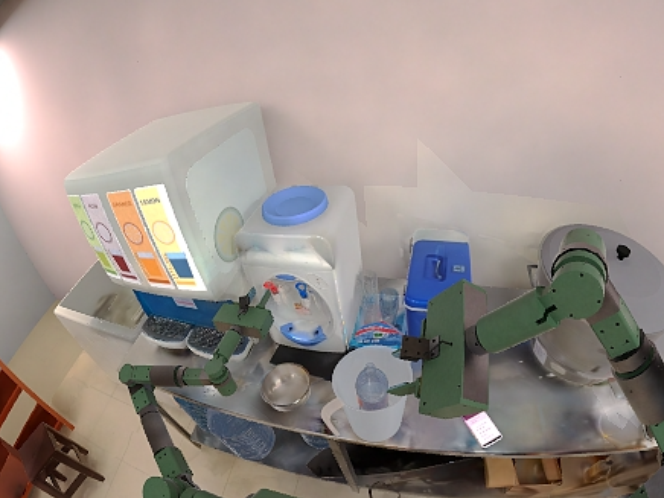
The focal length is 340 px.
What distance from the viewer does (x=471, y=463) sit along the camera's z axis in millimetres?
1308

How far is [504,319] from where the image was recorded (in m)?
0.29

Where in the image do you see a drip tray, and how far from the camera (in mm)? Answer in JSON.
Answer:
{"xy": [148, 331], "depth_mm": 1248}

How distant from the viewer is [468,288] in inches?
14.85

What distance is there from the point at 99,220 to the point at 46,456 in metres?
1.57

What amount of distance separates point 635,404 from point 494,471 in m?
1.25

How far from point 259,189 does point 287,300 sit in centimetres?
39.7

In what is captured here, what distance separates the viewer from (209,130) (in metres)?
0.87

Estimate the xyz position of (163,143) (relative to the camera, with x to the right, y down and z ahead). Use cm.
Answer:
(-47.1, -29.3, 83.5)

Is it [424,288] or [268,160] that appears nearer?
[424,288]

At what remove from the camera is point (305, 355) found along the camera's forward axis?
1.19 meters

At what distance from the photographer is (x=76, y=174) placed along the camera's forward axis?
0.84 metres

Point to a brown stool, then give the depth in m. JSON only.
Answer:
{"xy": [35, 448], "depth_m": 1.210}

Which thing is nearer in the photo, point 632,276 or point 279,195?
point 632,276

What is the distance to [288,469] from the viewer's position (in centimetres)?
143.6

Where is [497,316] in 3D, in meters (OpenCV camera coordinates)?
(0.161, 0.065, 0.298)

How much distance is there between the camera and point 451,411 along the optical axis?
317 millimetres

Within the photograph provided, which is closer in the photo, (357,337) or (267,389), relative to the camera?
(267,389)

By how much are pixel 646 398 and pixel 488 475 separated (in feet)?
4.15
